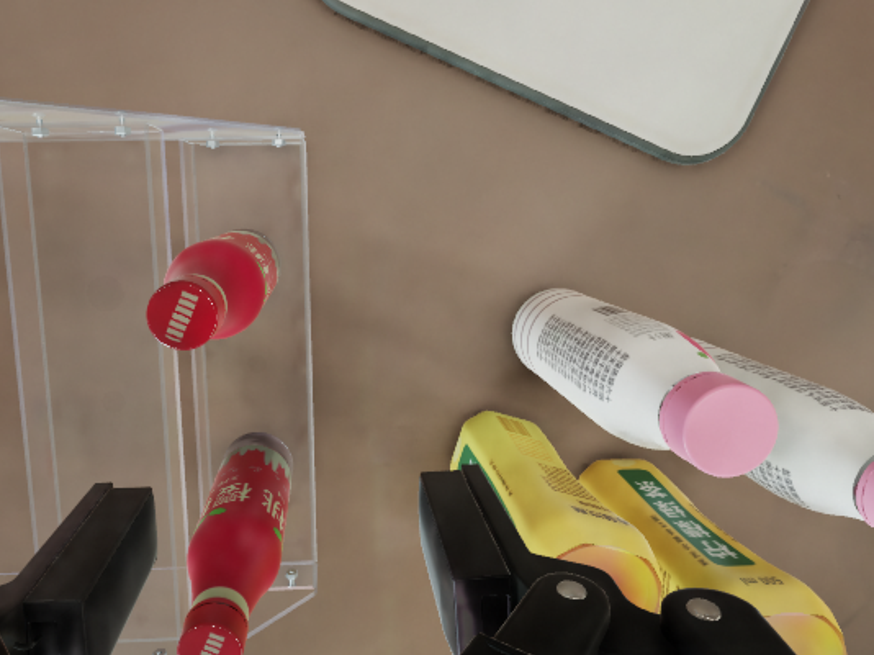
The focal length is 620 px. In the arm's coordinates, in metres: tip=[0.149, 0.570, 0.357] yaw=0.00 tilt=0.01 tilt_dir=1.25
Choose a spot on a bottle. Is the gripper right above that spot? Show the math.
Bottle: pixel (581, 365)
Spot straight below the gripper: (312, 315)
Gap right in the picture ≈ 0.137 m
Gap up in the picture ≈ -0.008 m
Picture right, in the arm's axes = (cos(yaw), sin(yaw)) = (cos(0.00), sin(0.00)) = (1.000, 0.000)
Picture up, in the arm's axes = (-sin(yaw), cos(yaw)) = (0.000, 1.000)
Move = gap right * picture right + gap up * picture up = 0.137 * (1.000, 0.000) + (-0.008) * (0.000, 1.000) = (0.137, -0.008) m
Goal = tip + move = (0.149, 0.570) + (0.137, -0.008) = (0.286, 0.562) m
Distance to move = sqrt(0.137^2 + (-0.008)^2) = 0.137 m
Lined up (within 0.02 m)? 0.137 >= 0.02, so no
